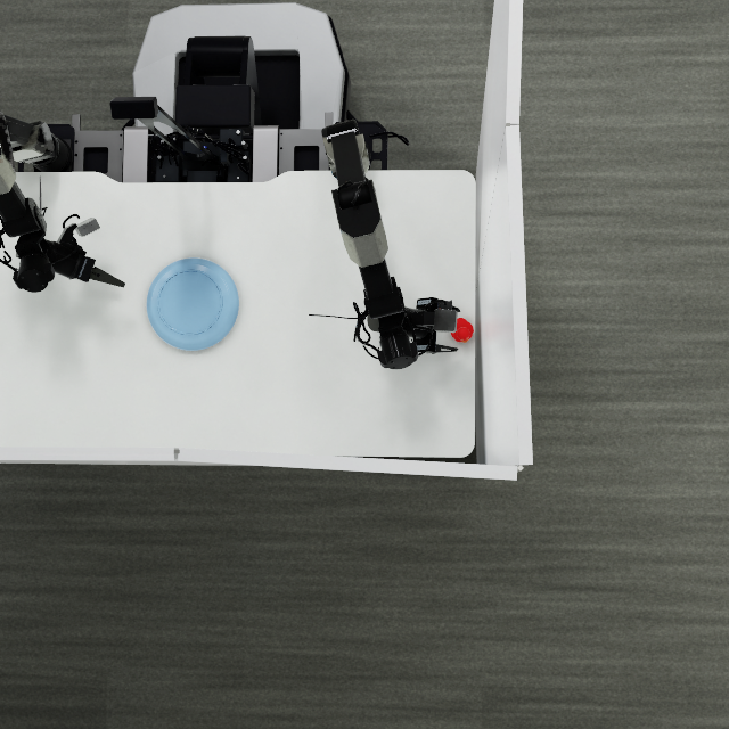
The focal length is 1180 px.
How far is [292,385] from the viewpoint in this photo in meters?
2.432

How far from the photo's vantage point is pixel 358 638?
3.122 meters

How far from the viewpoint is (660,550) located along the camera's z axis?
308.9cm

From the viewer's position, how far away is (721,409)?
3111 mm

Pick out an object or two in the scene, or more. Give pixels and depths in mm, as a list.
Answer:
- blue plate (187, 312): 2432 mm

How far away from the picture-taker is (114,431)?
2449 mm

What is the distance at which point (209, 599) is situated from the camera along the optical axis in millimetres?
3158

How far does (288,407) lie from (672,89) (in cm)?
150.7

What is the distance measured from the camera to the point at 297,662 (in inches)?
123.12

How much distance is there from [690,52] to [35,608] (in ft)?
7.648

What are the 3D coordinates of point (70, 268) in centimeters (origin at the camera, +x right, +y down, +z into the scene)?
(-58.3, -19.1, 233.0)

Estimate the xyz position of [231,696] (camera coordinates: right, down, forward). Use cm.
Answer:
(-35.3, 88.3, 313.1)

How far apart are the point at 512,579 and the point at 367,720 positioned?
532 mm

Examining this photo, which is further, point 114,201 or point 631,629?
point 631,629

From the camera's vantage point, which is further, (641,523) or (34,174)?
(641,523)

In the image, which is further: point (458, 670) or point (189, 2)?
point (189, 2)

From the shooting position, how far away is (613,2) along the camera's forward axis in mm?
3228

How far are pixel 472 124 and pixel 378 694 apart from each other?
155.3cm
